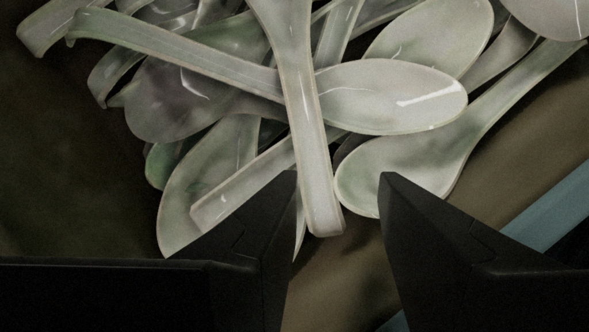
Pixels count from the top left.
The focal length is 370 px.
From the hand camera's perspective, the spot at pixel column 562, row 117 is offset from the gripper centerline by 0.2 inches up.
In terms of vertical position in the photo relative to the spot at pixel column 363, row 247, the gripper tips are further up.
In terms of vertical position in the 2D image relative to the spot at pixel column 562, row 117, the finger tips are further down.
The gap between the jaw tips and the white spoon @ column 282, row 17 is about 3.7 inches.
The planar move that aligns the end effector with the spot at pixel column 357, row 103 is 0.6 inches right and 0.2 inches up.
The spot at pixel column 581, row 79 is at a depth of 6.6 inches.
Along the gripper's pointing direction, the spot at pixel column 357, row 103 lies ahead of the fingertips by 2.8 inches.
